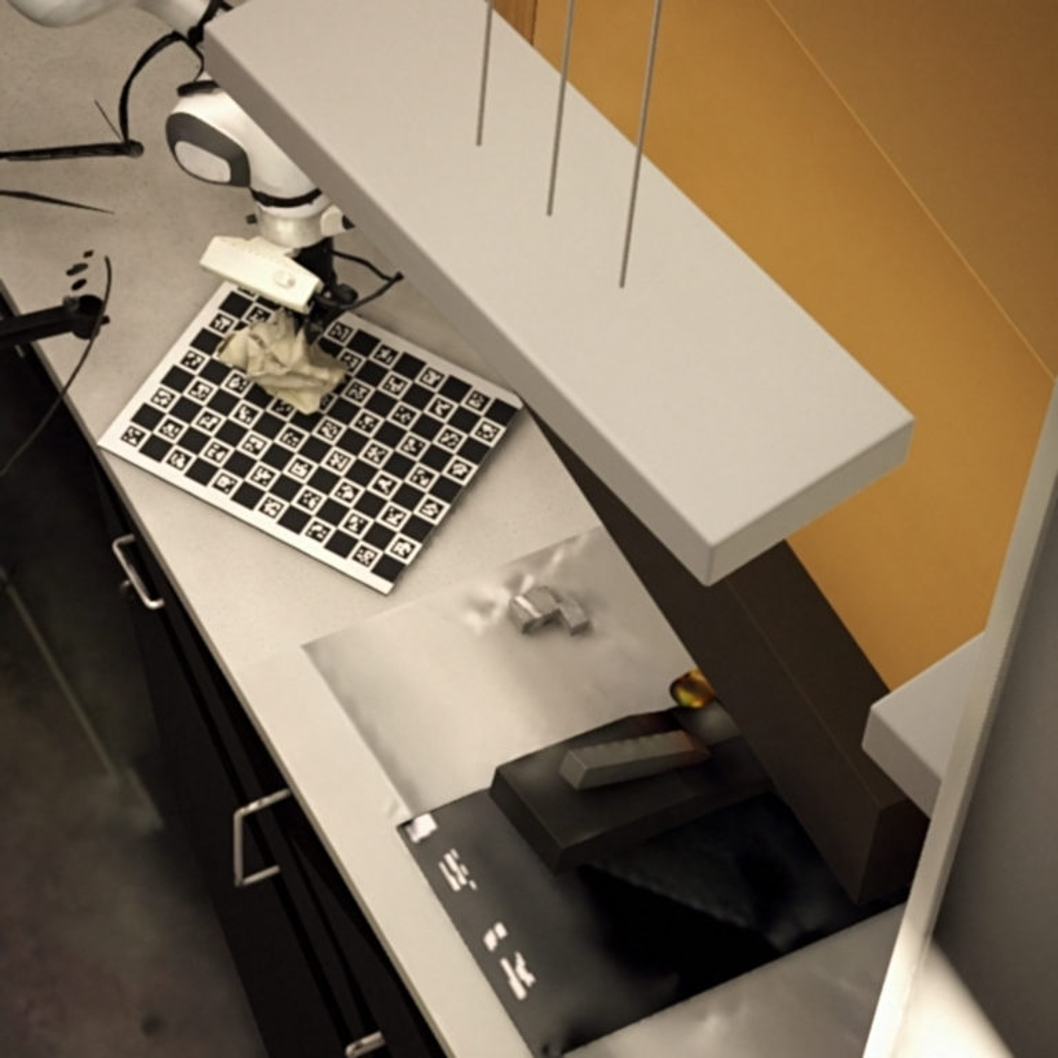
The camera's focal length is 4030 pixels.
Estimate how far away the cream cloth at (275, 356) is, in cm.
457.2
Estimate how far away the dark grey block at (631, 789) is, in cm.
413.0
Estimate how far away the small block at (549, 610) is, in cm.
435.2
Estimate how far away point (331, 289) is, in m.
4.33
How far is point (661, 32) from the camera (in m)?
3.40
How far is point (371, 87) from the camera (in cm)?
278.0
